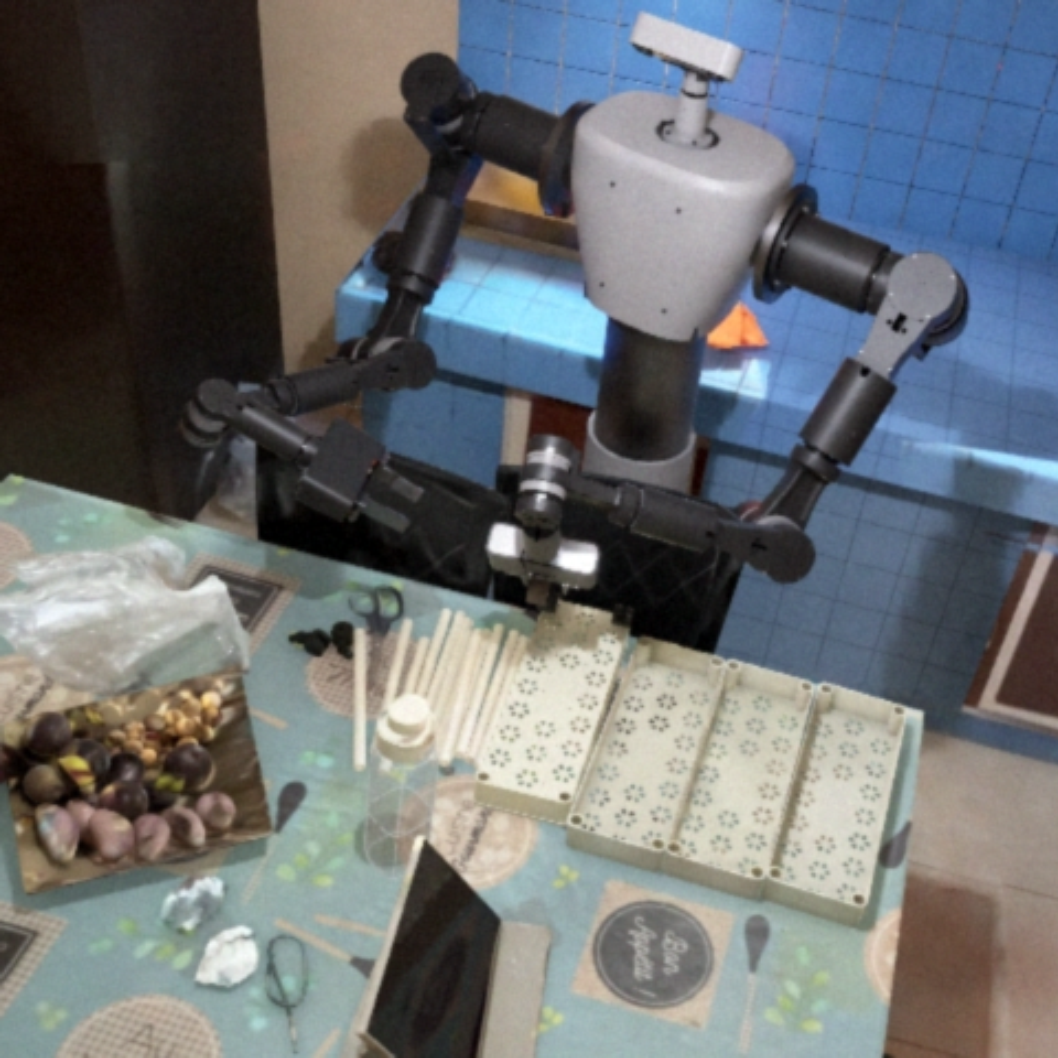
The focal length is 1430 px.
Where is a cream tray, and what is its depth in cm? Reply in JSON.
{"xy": [655, 668], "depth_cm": 211.1}
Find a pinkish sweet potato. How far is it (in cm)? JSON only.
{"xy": [115, 834], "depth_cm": 170.0}
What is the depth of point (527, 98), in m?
3.038
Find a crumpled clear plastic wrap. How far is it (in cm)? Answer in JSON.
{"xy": [111, 635], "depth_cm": 190.8}
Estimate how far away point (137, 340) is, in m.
2.794
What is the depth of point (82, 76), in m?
2.407
